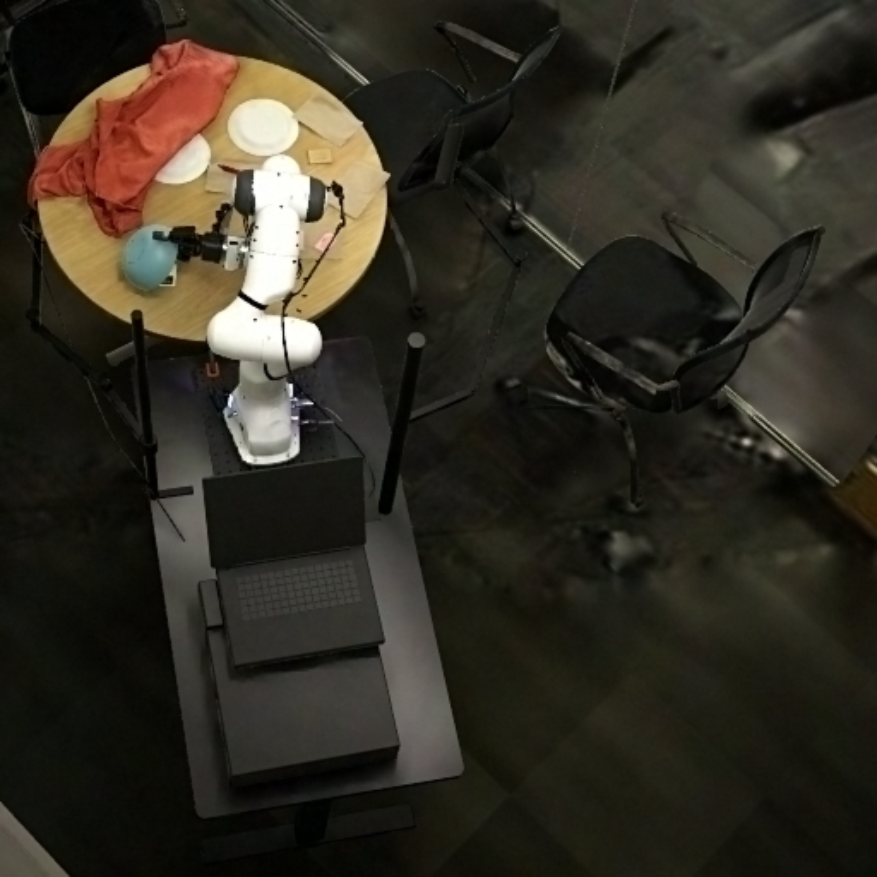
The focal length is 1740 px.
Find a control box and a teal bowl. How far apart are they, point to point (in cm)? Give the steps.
Control box: pixel (302, 704), depth ≈ 382.8 cm
Teal bowl: pixel (139, 262), depth ≈ 434.5 cm
Difference in the image plane ≈ 111.9 cm
Depth difference = 434.5 − 382.8 = 51.7 cm
Distance = √(difference in the image plane² + depth difference²) = √(111.9² + 51.7²) = 123.3 cm
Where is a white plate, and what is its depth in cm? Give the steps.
Position in the image: (252, 134)
Edge pixels: (228, 127), (297, 127)
Size in the image = 297 − 228 = 69 px
Actual size ≈ 18.7 cm
Depth = focal length × actual size / size in the image = 1740 × 18.7 / 69 = 471.6 cm
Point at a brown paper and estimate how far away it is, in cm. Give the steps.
Position in the image: (363, 180)
Edge pixels: (344, 174), (373, 197)
Size in the image = √((373 − 344)² + (197 − 174)²) = 37 px
Actual size ≈ 10.4 cm
Depth = focal length × actual size / size in the image = 1740 × 10.4 / 37 = 489.1 cm
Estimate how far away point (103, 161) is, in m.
4.534
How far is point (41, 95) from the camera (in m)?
5.014
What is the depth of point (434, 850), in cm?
459.4
